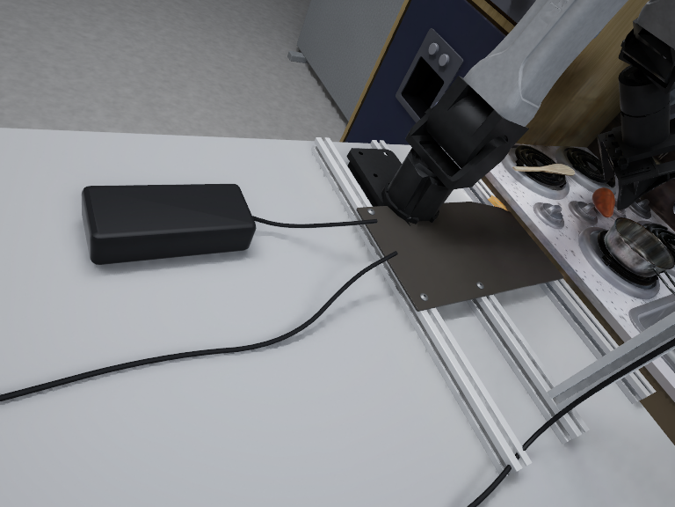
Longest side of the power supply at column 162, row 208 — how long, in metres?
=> Approx. 0.130 m.
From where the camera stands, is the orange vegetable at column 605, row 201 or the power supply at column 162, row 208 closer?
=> The power supply.
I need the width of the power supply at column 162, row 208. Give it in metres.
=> Approx. 0.063 m.
